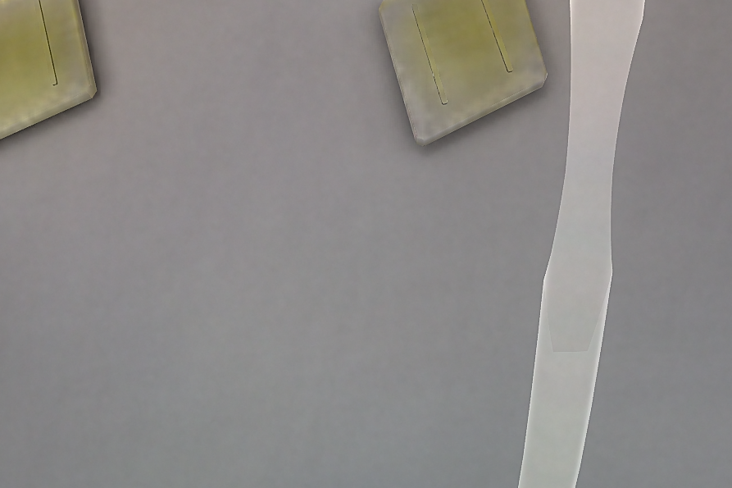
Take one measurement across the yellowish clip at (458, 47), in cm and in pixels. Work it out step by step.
Physical size ≈ 2.4 cm
Opposite edges: (394, 67), (532, 25)
Size in pixels = sqrt((532 - 394)^2 + (67 - 25)^2) = 144 px
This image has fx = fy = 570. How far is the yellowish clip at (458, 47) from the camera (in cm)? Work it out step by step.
Depth = focal length * physical size / size in pixels = 570 * 2.4 / 144 = 9.5 cm
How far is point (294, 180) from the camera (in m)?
0.088
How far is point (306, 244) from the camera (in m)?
0.084
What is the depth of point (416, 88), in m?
0.089
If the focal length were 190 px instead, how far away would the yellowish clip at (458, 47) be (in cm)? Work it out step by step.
Depth = focal length * physical size / size in pixels = 190 * 2.4 / 144 = 3.2 cm
